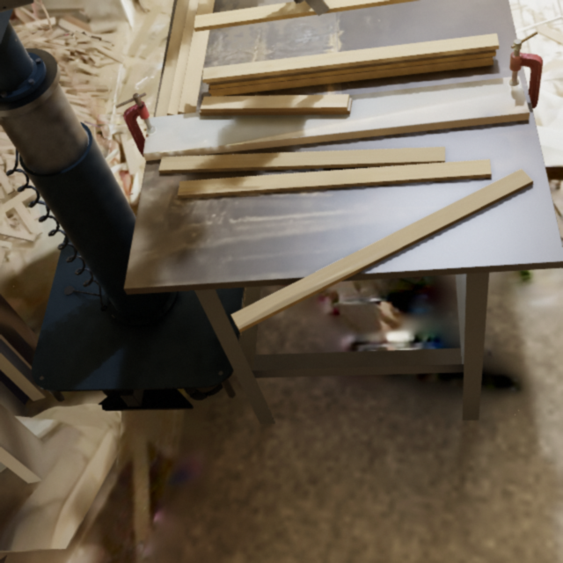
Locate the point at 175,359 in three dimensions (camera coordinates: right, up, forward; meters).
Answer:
(-0.258, -0.190, 1.961)

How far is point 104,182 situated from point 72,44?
1438mm

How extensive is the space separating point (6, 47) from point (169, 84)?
1.133 ft

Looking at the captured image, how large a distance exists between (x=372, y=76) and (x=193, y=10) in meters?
0.45

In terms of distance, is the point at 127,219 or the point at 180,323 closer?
the point at 127,219

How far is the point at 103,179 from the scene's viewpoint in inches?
65.56

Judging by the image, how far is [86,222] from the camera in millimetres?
1702

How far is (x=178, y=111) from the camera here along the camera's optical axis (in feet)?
5.10

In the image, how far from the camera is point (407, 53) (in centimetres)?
149.6

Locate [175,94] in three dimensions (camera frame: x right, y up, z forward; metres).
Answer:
(-0.209, 0.369, 1.588)

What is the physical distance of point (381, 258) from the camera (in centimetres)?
130.4

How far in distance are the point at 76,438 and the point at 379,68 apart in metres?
1.16

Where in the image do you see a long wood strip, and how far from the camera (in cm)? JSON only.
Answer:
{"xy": [189, 24], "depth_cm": 170.0}

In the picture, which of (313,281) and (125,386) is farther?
(125,386)

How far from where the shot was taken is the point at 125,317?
204.1 cm

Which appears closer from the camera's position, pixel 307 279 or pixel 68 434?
pixel 307 279

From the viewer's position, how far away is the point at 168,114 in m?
1.56

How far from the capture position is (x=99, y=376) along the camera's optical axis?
1.97 meters
